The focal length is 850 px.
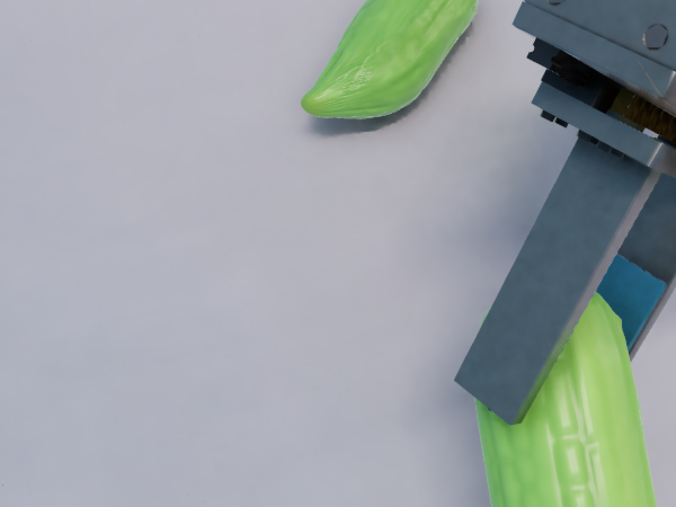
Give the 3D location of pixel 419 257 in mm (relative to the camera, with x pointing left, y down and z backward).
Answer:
(-39, 2, -401)

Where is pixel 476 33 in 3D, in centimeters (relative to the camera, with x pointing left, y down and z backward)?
(-7.6, -12.1, -46.0)

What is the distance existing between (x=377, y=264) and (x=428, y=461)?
96 millimetres

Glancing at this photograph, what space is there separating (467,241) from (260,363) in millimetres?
112

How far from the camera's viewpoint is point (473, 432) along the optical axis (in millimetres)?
361

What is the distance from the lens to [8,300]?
40.8cm

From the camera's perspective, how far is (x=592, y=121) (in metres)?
0.196

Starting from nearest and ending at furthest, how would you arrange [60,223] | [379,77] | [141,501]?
[141,501]
[379,77]
[60,223]

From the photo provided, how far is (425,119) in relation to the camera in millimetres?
436

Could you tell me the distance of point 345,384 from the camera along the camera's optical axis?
0.376m

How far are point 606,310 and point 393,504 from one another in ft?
0.484

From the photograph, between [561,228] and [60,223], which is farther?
[60,223]

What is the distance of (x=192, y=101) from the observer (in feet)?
1.481

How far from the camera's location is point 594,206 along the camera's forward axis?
0.703 ft

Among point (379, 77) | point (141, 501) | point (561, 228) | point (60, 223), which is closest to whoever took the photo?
point (561, 228)

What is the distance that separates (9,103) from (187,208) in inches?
4.47

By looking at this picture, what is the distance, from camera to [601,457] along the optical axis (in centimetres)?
22.5

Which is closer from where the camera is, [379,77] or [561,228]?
[561,228]

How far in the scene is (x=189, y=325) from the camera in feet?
1.295

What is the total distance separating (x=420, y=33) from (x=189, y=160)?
0.130 m

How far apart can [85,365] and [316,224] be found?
0.393 feet

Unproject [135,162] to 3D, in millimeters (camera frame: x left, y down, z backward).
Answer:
(98, -45, -437)

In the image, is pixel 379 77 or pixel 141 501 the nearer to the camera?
pixel 141 501
